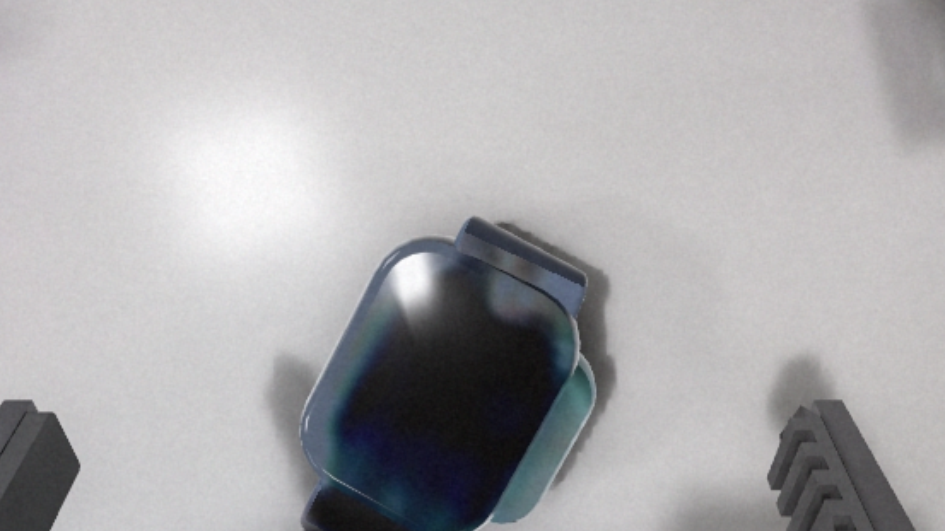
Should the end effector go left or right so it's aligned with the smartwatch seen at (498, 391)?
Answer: right
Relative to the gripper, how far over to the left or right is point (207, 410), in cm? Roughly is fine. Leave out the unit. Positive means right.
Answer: -5
